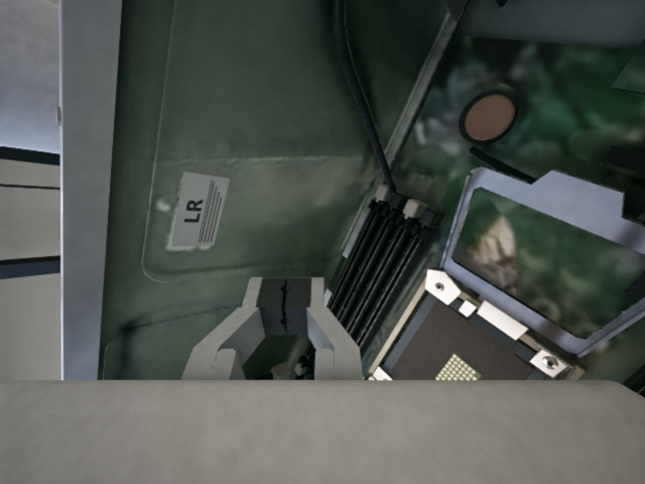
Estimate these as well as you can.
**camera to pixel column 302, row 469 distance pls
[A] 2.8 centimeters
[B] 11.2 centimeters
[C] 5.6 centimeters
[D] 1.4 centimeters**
C

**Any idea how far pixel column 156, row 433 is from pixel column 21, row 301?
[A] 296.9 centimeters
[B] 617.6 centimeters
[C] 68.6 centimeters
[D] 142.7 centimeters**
D

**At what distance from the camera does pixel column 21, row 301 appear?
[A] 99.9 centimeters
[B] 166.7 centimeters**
A

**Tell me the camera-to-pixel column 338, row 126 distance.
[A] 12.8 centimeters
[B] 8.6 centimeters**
A

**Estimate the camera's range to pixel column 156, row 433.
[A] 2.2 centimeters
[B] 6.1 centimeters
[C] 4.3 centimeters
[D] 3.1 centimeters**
B

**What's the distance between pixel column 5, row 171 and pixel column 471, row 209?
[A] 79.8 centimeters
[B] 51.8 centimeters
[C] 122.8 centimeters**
C

